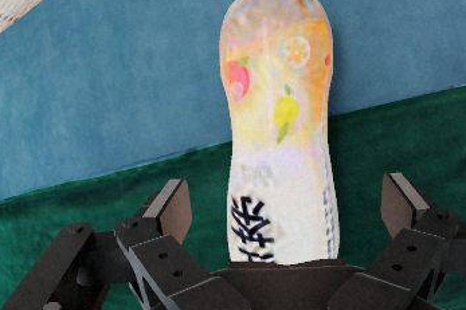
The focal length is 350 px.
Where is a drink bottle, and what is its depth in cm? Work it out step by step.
Pixel: (281, 161)
Edge pixels: (232, 127), (327, 124)
Apparent span = √((327 - 232)² + (127 - 124)²) = 95 px
Real span ≈ 5.1 cm
Distance = focal length × real span / apparent span = 350 × 5.1 / 95 = 18.8 cm
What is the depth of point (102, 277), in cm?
9.8
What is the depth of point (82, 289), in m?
0.096
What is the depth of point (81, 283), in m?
0.097
